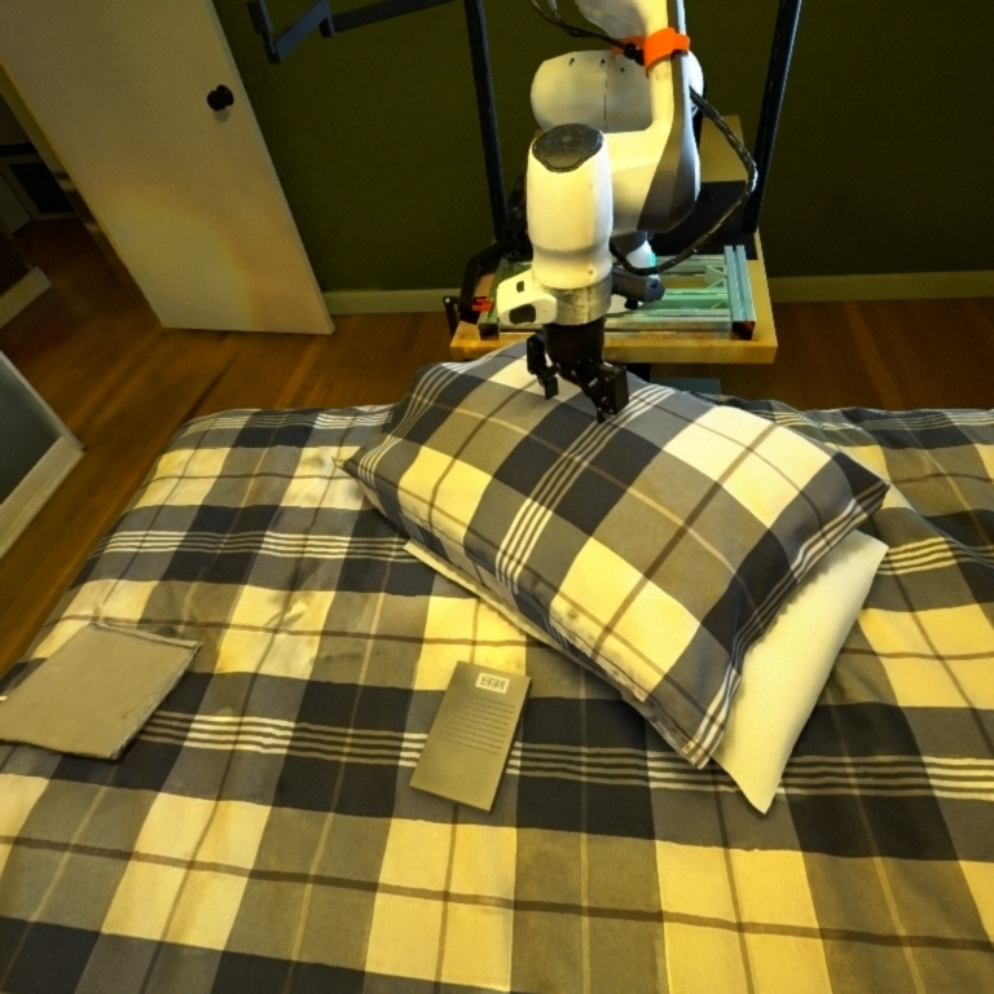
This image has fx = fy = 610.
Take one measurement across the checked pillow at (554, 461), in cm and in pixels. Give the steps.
True size: about 62.0 cm
Edges: (419, 369), (775, 613)
Size in pixels = sqrt((775 - 419)^2 + (613 - 369)^2) = 432 px
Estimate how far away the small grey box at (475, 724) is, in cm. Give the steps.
True size: about 17.2 cm
Edges: (449, 803), (494, 669)
Size in pixels = sqrt((494 - 449)^2 + (803 - 669)^2) = 141 px
Depth = focal length * true size / size in pixels = 610 * 17.2 / 141 = 74.4 cm
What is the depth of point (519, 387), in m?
0.895
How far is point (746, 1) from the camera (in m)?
1.741
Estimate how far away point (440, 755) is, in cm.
75.7
